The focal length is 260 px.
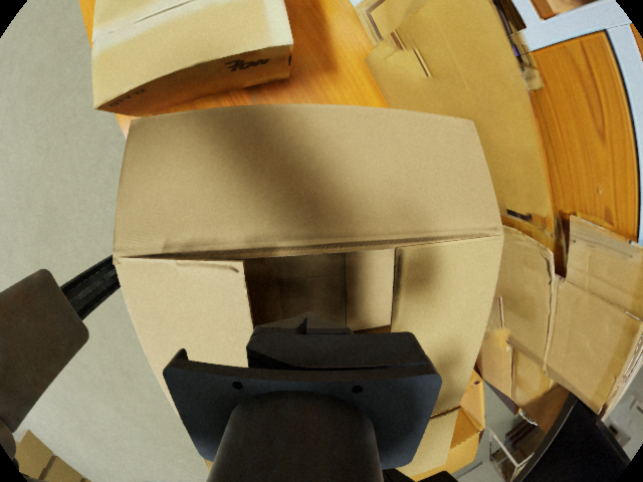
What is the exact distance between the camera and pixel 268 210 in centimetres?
21.6

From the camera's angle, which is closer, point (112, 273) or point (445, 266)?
point (445, 266)

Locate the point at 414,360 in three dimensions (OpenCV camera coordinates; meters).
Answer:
(0.033, 0.042, 0.082)

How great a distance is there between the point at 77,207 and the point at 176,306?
5.327 ft

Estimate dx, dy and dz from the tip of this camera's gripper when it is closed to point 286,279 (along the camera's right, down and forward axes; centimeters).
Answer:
(-5.9, 1.9, 32.2)

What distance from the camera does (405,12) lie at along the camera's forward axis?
11.74 inches

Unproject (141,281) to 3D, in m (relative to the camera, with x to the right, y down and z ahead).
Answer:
(-0.158, 0.036, 0.191)

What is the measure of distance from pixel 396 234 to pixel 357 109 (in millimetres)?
135

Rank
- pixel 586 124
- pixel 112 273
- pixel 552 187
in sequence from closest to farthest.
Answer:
pixel 586 124
pixel 552 187
pixel 112 273

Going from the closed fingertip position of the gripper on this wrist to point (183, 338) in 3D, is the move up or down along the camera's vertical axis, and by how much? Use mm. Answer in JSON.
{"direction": "down", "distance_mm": 31}

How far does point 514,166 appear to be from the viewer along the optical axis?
0.843 feet

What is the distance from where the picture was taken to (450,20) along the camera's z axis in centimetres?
21.4

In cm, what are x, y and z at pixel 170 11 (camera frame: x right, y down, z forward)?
(-21.1, -32.0, 22.0)

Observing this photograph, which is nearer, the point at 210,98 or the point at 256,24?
the point at 256,24

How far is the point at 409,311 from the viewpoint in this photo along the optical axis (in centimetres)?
24.5

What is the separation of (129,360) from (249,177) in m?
1.968

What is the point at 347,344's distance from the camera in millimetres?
97

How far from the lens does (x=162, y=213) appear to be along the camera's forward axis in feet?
0.664

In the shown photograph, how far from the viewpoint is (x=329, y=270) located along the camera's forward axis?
51.2cm

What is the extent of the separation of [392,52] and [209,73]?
287 mm

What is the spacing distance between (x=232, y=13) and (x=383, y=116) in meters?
0.247

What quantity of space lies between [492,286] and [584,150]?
7.64 inches

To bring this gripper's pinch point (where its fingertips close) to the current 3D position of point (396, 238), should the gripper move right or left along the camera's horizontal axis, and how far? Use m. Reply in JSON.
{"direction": "right", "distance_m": 0.075}

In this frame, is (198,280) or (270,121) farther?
(270,121)

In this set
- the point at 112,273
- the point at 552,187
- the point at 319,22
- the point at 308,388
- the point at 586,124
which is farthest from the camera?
the point at 112,273

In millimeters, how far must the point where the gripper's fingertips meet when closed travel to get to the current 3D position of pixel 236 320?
57

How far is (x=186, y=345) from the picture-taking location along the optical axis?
0.666ft
